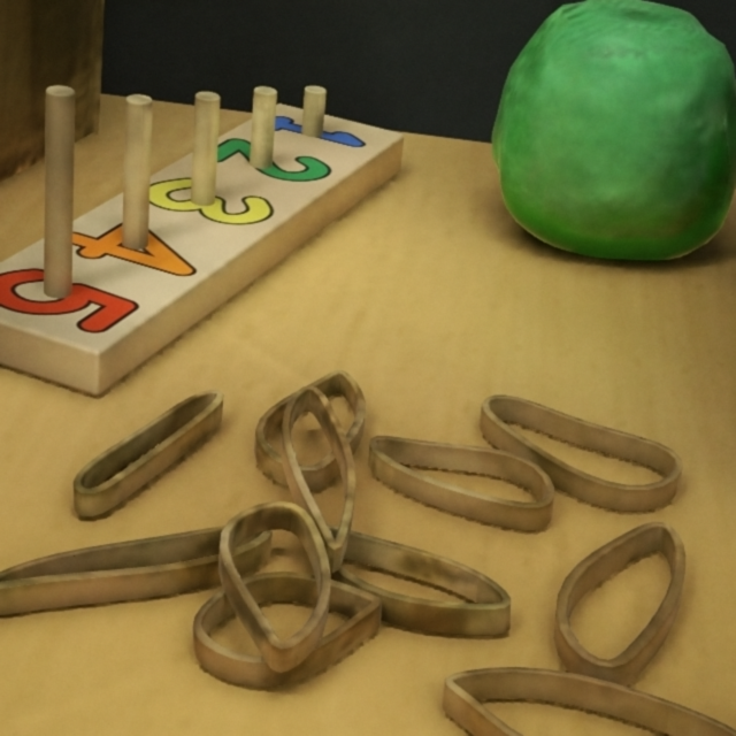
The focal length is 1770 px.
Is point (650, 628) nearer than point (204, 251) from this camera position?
Yes

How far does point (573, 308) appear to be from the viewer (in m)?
0.515

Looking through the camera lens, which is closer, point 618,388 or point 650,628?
point 650,628

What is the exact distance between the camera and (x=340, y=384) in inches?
17.53

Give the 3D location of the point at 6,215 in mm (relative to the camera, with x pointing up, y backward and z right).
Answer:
(46, -539, -110)

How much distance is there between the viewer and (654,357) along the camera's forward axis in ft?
1.604

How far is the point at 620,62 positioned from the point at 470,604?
22.9 cm

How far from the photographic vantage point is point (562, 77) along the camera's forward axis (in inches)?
20.85

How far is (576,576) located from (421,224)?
22.4cm

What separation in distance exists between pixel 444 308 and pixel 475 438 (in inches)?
3.17

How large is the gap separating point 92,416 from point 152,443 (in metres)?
0.024

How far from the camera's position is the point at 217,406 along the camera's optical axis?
41.9 centimetres

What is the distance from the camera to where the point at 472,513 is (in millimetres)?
395

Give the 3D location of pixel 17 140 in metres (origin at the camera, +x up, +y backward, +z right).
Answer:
(0.073, -0.567, -0.112)

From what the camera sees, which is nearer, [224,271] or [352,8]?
[224,271]

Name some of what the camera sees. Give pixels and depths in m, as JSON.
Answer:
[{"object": "wooden peg board", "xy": [145, 283], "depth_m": 0.467}, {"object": "green ball", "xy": [605, 156], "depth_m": 0.525}]

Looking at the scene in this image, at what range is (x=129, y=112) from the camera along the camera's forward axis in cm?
47.2

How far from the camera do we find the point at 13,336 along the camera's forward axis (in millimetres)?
437
